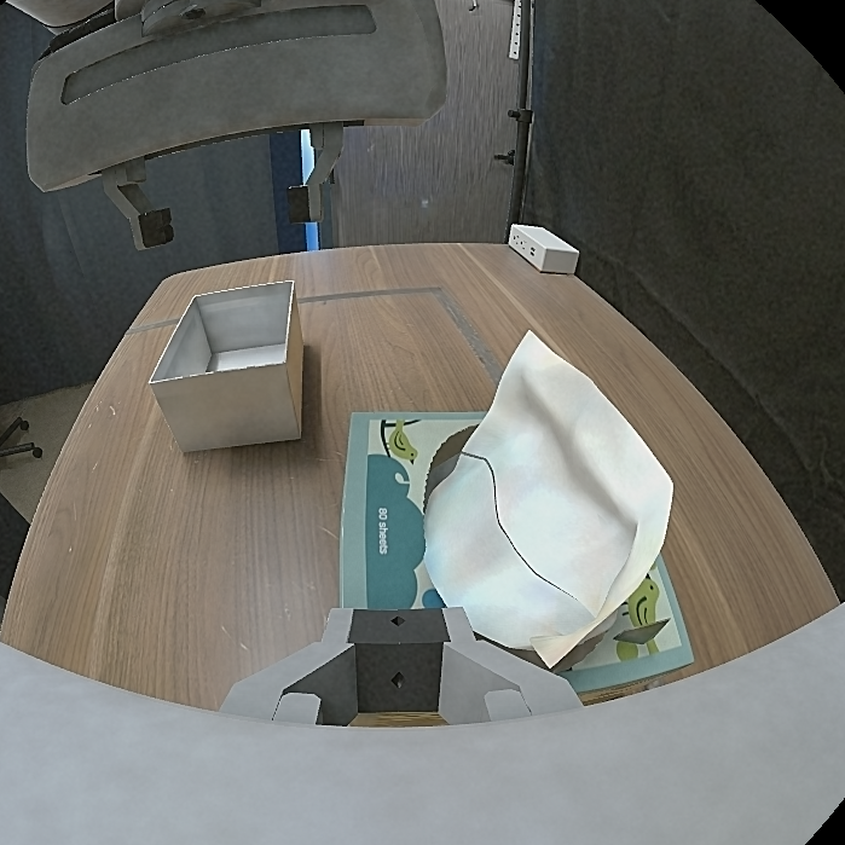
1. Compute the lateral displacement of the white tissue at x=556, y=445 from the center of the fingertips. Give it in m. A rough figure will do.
Right: 0.04 meters.
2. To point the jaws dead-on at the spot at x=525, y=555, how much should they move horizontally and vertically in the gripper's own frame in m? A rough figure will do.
Right: 0.03 meters, up: 0.02 meters.
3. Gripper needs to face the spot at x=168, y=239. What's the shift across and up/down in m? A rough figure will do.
Left: 0.11 meters, up: 0.14 meters.
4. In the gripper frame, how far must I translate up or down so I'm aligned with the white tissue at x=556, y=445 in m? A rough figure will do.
Up: 0.04 meters.
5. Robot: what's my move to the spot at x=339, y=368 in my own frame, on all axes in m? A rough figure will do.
Left: 0.05 meters, up: 0.10 meters, forward: 0.33 meters.
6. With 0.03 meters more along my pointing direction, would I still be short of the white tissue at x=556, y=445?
No.
